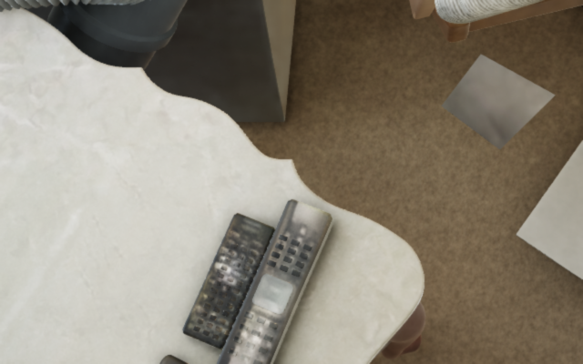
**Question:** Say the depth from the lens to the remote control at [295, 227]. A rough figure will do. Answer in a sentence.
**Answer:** Its depth is about 1.1 m.

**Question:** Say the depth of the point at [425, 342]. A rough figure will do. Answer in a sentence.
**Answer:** Its depth is about 1.7 m.

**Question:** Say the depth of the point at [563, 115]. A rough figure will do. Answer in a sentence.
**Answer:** Its depth is about 1.7 m.

